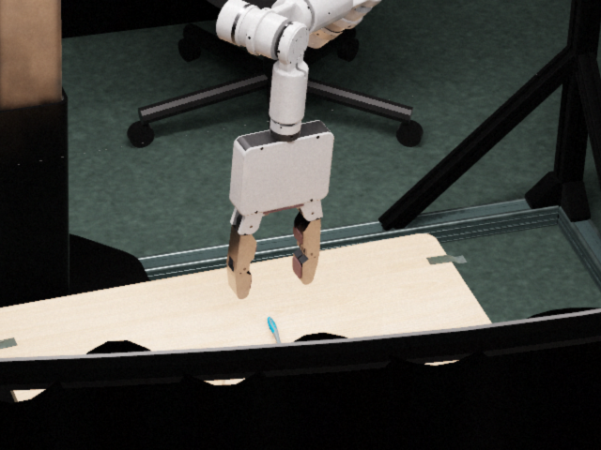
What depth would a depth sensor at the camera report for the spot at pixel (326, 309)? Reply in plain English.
From where the picture was taken, the spot at pixel (326, 309) is about 4.50 m away.
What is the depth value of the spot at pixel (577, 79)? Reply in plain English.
The camera's distance to the spot at pixel (577, 79) comes out to 5.57 m.
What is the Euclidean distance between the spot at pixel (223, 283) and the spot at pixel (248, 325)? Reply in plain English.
distance from the spot at pixel (223, 283) to the spot at pixel (248, 325) is roughly 0.12 m
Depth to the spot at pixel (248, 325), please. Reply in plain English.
The camera is separated from the spot at pixel (248, 325) by 4.46 m.
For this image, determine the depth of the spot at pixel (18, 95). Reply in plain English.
The spot at pixel (18, 95) is at a depth of 4.66 m.
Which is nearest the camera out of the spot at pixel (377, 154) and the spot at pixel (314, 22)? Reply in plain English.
When the spot at pixel (377, 154) and the spot at pixel (314, 22) are compared by distance to the camera, the closer is the spot at pixel (314, 22).
